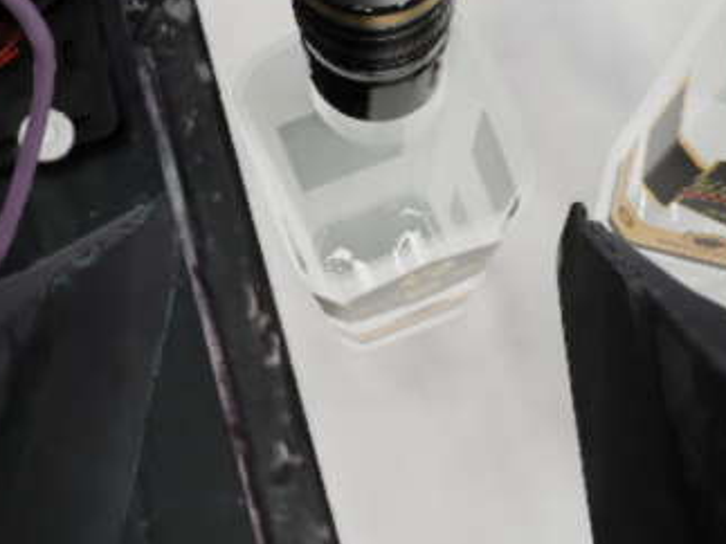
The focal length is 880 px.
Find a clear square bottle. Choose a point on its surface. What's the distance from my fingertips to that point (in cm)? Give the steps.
Where the fingertips would meet: pixel (368, 200), depth ~ 14.4 cm
Clear square bottle: pixel (354, 212), depth ~ 20.8 cm
Ahead = object depth - fingertip depth = 20.8 - 14.4 = 6.4 cm
Right of the fingertips ~ -0.5 cm
Down from the fingertips ~ 0.0 cm
Straight-line distance = sqrt(ahead**2 + right**2 + down**2) = sqrt(6.4**2 + (-0.5)**2 + 0.0**2) = 6.4 cm
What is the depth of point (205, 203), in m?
0.434
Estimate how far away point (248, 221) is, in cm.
43.2
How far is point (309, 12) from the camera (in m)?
0.145
